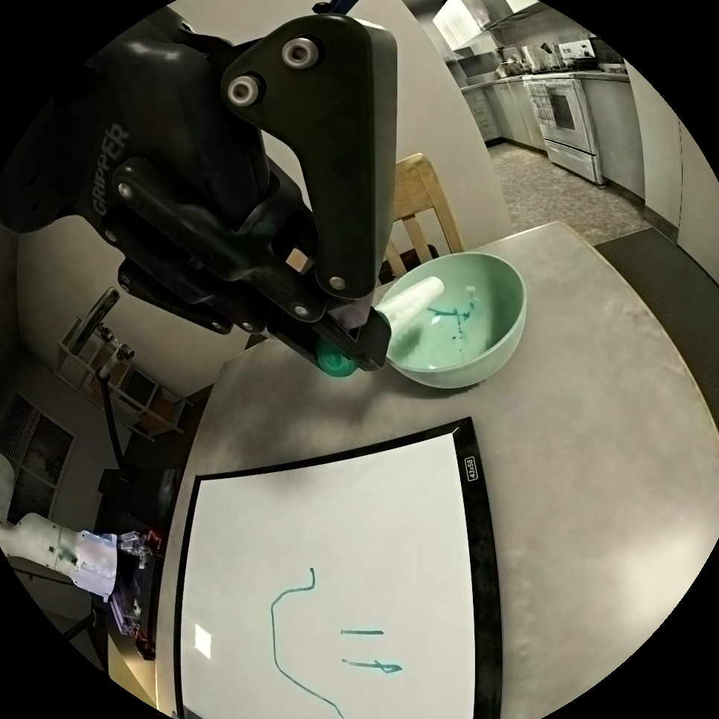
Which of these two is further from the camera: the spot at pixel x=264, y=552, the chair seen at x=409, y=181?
The chair seen at x=409, y=181

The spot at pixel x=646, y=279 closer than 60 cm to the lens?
Nope

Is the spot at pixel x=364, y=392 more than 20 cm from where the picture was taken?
Yep

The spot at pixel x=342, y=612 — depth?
About 16.6 cm

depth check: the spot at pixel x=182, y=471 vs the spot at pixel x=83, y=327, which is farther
The spot at pixel x=182, y=471

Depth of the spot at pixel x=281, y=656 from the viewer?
About 14.9 cm

